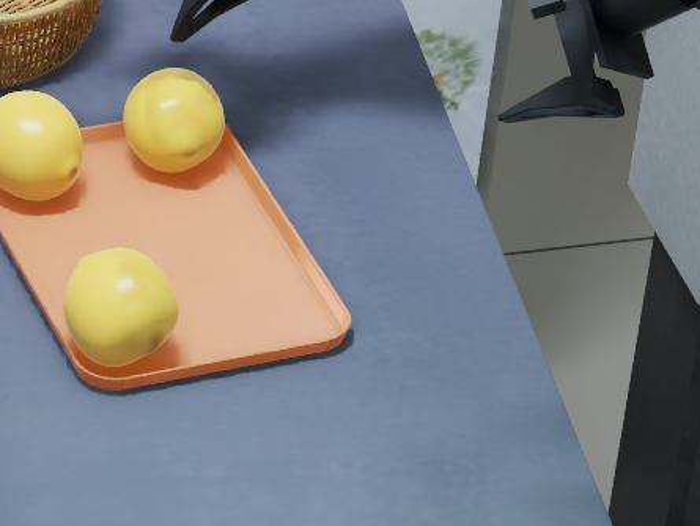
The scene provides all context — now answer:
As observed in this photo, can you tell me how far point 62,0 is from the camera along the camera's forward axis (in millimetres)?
3362

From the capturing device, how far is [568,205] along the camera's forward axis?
4616mm

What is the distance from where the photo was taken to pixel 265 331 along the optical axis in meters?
3.18

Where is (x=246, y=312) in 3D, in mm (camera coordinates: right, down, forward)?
(-76, 36, 3199)

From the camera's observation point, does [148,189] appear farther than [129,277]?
Yes

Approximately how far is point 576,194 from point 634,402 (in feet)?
4.13

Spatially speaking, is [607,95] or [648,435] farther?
[648,435]

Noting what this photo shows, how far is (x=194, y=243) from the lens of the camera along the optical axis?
326.1 centimetres

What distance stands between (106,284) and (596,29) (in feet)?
1.50

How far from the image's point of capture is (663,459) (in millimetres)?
3342

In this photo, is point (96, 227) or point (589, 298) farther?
point (589, 298)

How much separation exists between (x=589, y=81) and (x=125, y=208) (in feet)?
1.85

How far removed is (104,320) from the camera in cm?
308.6

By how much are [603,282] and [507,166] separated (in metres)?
0.22

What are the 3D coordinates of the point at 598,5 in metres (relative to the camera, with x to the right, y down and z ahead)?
(0.162, -0.168, 2.837)

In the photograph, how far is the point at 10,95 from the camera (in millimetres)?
3263

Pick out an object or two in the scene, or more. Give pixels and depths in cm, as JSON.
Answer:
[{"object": "yellow citrus fruit", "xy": [21, 139], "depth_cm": 323.7}]

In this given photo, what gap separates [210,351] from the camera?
3158 millimetres
